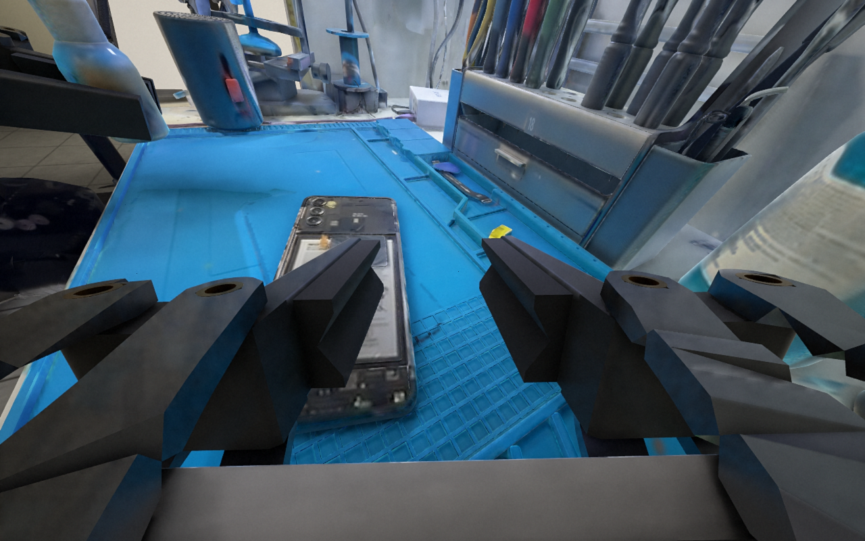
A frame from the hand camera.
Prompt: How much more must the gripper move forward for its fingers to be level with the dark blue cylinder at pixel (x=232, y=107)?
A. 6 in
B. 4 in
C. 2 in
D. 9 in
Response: D. 9 in

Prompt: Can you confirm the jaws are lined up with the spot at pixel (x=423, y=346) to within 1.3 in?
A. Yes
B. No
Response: B. No

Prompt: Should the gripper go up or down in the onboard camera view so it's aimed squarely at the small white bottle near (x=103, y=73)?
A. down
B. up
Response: B. up

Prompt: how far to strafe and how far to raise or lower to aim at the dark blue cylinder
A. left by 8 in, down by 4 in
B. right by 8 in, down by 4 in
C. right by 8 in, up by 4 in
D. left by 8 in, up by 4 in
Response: D. left by 8 in, up by 4 in

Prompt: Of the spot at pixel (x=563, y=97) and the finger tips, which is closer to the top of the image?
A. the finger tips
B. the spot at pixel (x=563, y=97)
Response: B. the spot at pixel (x=563, y=97)

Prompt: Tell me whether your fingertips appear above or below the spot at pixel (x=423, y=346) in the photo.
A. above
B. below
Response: A. above

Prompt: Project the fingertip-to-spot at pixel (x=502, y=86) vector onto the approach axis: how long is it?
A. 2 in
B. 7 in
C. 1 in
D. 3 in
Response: B. 7 in

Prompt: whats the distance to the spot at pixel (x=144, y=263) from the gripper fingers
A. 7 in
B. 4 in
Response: A. 7 in

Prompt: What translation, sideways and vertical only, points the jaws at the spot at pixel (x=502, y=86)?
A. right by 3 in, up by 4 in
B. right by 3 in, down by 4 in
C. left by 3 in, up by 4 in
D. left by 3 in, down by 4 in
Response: A. right by 3 in, up by 4 in

